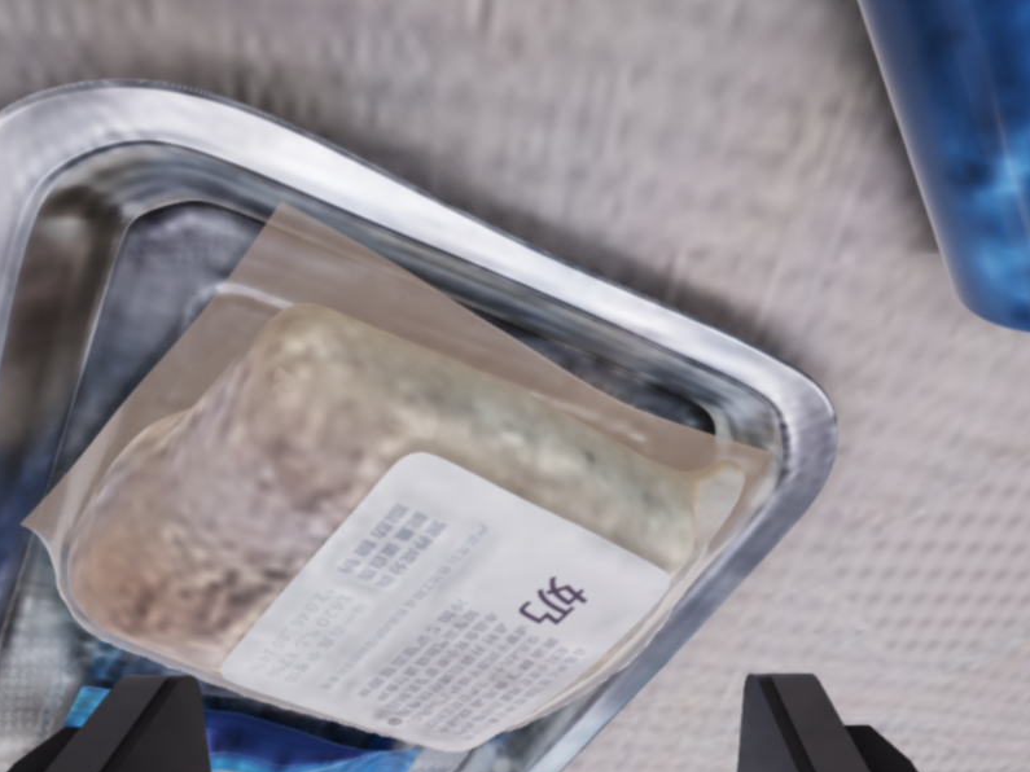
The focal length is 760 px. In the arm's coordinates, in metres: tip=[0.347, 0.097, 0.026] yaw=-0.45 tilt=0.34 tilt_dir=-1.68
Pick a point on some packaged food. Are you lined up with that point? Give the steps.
Packaged food: at (299, 473)
Where the gripper would land: (454, 418)
Offset right in the picture ≈ -0.026 m
Offset up in the picture ≈ -0.003 m
Picture right, in the arm's axes = (cos(yaw), sin(yaw)) = (cos(-0.45), sin(-0.45)) = (0.900, -0.435)
Picture up, in the arm's axes = (-sin(yaw), cos(yaw)) = (0.435, 0.900)
Move = offset right × picture right + offset up × picture up = -0.026 × (0.900, -0.435) + (-0.003) × (0.435, 0.900) = (-0.025, 0.009) m
New position = tip + move = (0.347, 0.097) + (-0.025, 0.009) = (0.322, 0.106) m
Length of the move = √((-0.025)² + 0.009²) = 0.027 m
Lined up (within 0.02 m)? 0.027 ≥ 0.02, so no
